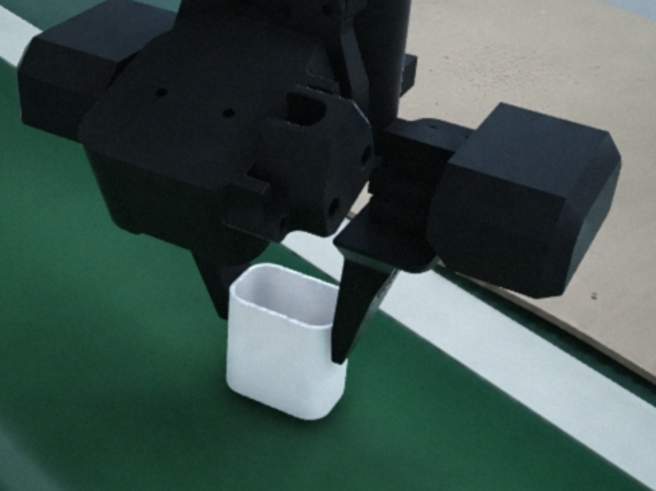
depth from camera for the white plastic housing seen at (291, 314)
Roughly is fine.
approximately 39cm

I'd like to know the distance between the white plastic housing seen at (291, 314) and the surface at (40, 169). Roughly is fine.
approximately 18cm

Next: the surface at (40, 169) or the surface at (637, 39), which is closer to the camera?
the surface at (40, 169)

